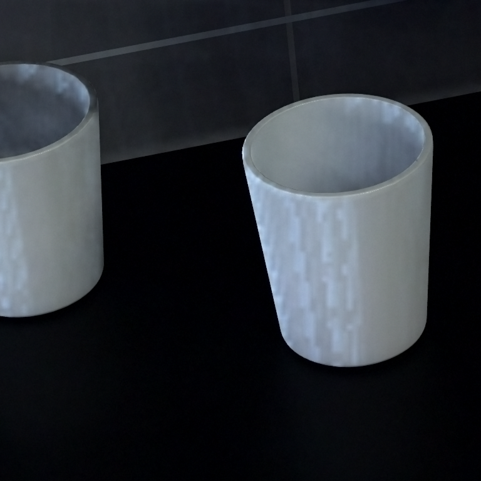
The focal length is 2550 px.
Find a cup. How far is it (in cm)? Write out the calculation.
Location: (351, 168)
Edges: (337, 93), (337, 366)
Size in pixels = 366 - 93 = 273 px
True size ≈ 12.3 cm
Depth = focal length * true size / size in pixels = 2550 * 12.3 / 273 = 114.9 cm
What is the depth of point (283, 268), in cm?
113.0
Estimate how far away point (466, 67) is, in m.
1.325
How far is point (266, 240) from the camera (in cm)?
113.1
